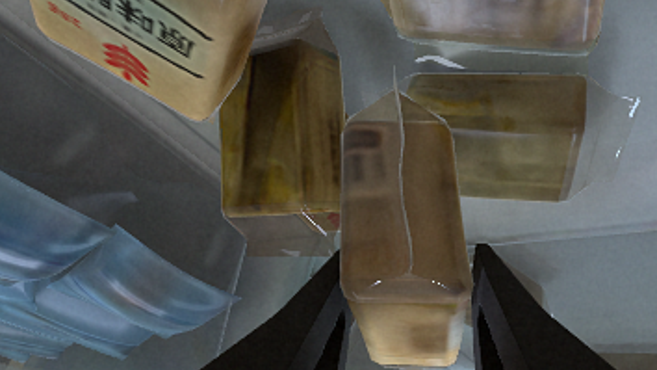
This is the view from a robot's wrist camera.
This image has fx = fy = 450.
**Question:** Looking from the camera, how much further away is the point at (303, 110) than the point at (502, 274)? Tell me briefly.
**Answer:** Roughly 82 millimetres.

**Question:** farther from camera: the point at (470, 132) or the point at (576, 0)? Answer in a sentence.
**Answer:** The point at (470, 132), it's more distant.

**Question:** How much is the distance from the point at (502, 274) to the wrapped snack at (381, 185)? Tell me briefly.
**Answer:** About 31 millimetres.

